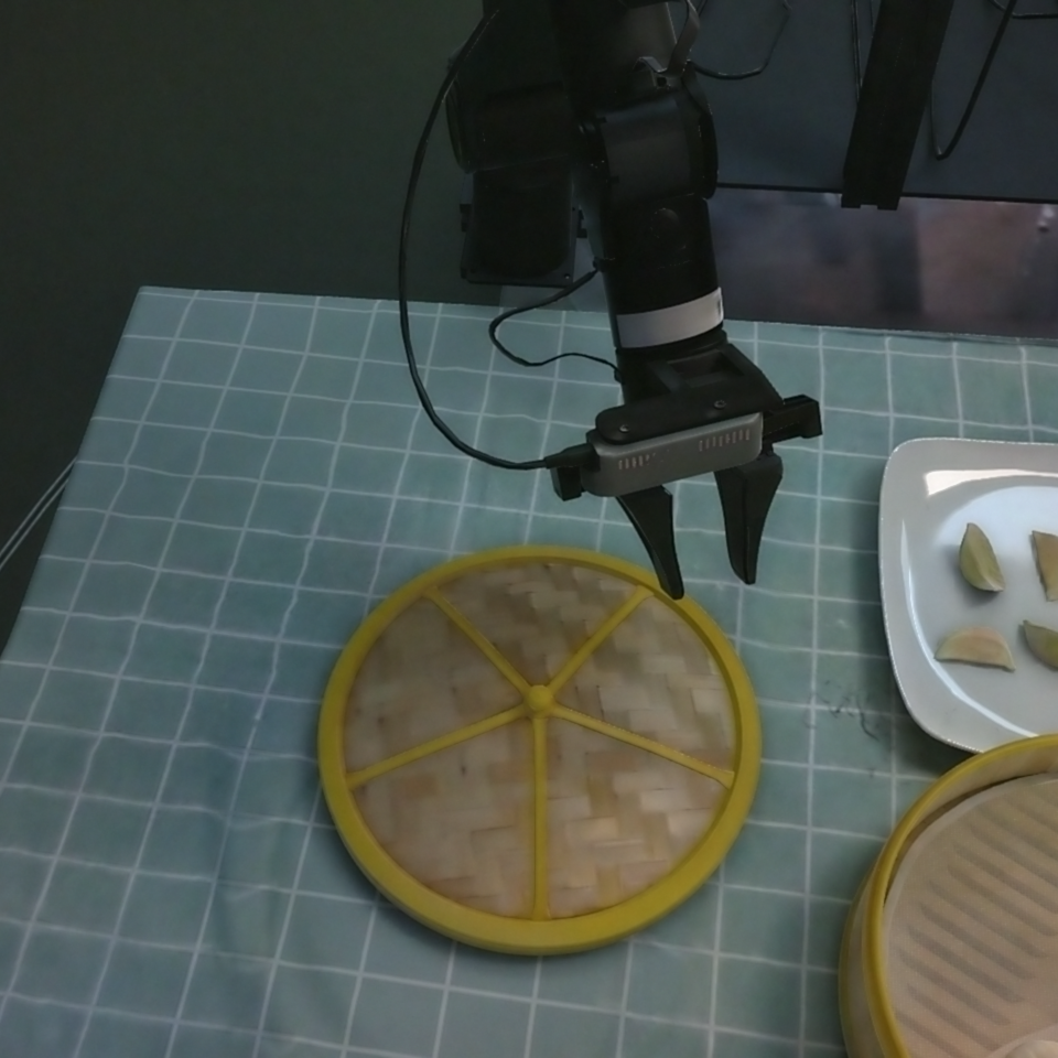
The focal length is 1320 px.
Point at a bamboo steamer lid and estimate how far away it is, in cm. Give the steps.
Position in the image: (529, 831)
Endpoints: (317, 750), (761, 750)
Span in pixels = 761 - 317 = 444 px
True span ≈ 25.7 cm
Distance from the camera = focal length · true span / span in pixels = 1320 · 25.7 / 444 = 76.4 cm
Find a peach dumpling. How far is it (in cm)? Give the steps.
Position in the image: (975, 648)
Endpoints: (941, 640), (1009, 650)
Span in pixels = √((1009 - 941)² + (650 - 640)²) = 69 px
True span ≈ 3.9 cm
Distance from the camera = focal length · true span / span in pixels = 1320 · 3.9 / 69 = 74.6 cm
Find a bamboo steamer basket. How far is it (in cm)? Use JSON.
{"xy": [863, 999], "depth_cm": 65.1}
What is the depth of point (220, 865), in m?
0.749
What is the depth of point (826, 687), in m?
0.803
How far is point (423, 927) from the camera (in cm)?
72.6
